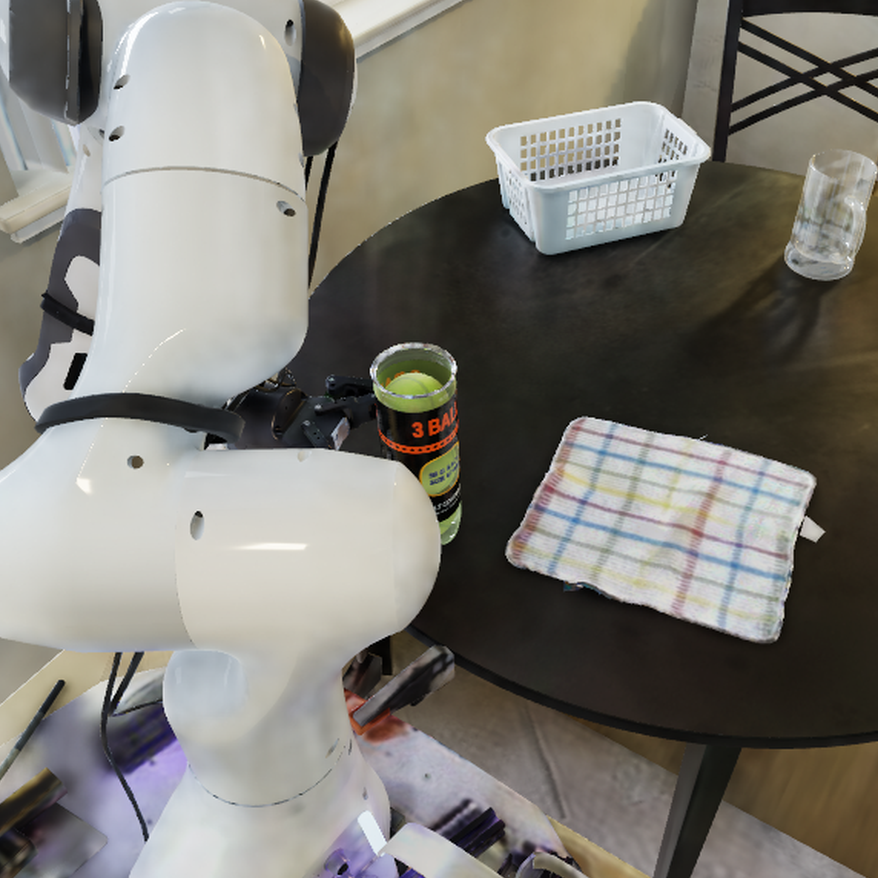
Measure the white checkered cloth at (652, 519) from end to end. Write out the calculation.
Actual size ~ 27.8 cm
Edge pixels: (537, 488), (793, 558)
Size in the image = sqrt((793 - 537)**2 + (558 - 488)**2) = 265 px
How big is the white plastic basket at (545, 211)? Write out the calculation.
Actual size ~ 30.3 cm
Edge pixels: (502, 195), (710, 153)
Size in the image = sqrt((710 - 502)**2 + (195 - 153)**2) = 212 px
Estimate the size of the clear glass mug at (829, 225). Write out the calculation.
Actual size ~ 17.4 cm
Edge pixels: (814, 279), (850, 150)
Size in the image = sqrt((850 - 814)**2 + (279 - 150)**2) = 134 px
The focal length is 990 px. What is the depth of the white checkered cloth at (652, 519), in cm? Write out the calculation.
Distance = focal length * actual size / size in the image = 990 * 27.8 / 265 = 103.9 cm
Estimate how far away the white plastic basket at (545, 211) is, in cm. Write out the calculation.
Distance = focal length * actual size / size in the image = 990 * 30.3 / 212 = 141.5 cm
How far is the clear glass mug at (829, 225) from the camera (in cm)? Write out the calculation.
Distance = focal length * actual size / size in the image = 990 * 17.4 / 134 = 128.6 cm
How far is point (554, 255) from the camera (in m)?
1.410
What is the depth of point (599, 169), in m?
1.542
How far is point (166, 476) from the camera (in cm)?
50.7
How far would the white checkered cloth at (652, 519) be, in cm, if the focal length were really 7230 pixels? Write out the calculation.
Distance = focal length * actual size / size in the image = 7230 * 27.8 / 265 = 758.5 cm
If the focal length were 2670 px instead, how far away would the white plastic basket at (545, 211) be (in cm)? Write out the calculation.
Distance = focal length * actual size / size in the image = 2670 * 30.3 / 212 = 381.6 cm
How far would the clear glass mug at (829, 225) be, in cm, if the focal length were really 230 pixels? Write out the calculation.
Distance = focal length * actual size / size in the image = 230 * 17.4 / 134 = 29.9 cm
